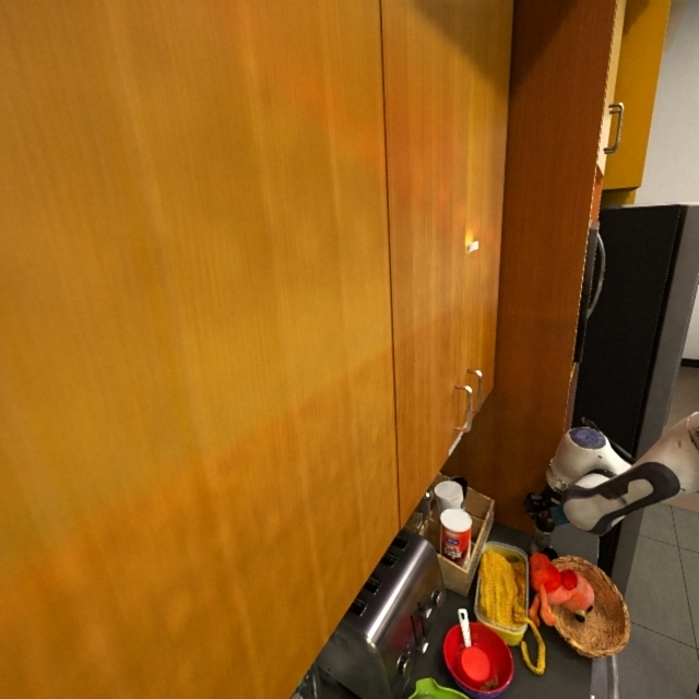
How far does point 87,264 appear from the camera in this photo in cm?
20.0

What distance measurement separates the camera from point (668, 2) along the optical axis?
1088mm

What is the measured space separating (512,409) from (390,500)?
65.0 cm

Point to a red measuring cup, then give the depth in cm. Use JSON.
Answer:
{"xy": [474, 665], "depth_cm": 79.2}

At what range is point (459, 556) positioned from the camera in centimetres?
98.9

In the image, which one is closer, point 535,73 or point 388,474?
point 388,474

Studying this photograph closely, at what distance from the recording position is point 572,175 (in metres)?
0.840

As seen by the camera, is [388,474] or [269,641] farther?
[388,474]

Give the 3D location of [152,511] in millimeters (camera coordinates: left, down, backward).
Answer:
(128, 105, -247)

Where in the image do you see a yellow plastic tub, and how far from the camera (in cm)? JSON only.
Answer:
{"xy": [511, 640], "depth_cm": 85.5}

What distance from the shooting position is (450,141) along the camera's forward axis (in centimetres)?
59.3

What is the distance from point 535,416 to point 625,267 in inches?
28.25

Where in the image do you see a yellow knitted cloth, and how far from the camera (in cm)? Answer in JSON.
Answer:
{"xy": [496, 603], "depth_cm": 90.1}

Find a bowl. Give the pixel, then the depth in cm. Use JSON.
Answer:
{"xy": [504, 661], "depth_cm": 82.0}

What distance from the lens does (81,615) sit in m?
0.218

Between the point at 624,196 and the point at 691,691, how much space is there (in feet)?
7.181

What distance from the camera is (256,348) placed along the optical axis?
30.7 centimetres

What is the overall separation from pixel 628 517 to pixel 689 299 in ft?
3.013

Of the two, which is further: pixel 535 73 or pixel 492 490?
pixel 492 490

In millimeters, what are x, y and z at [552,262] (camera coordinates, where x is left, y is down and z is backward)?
(-484, -208, -913)

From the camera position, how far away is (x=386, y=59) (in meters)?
0.412
